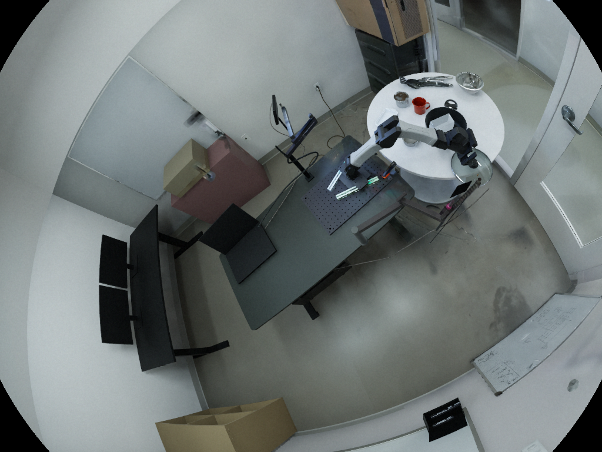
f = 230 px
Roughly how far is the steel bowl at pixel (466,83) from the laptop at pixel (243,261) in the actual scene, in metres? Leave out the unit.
1.93
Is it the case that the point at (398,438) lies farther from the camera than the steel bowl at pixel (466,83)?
no
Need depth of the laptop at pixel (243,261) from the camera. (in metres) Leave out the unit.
1.42
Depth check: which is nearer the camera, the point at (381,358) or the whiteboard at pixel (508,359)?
whiteboard at pixel (508,359)
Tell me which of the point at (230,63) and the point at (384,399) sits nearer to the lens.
point at (384,399)
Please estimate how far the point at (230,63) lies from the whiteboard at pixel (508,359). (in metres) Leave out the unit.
2.99
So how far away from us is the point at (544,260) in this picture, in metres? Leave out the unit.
1.09
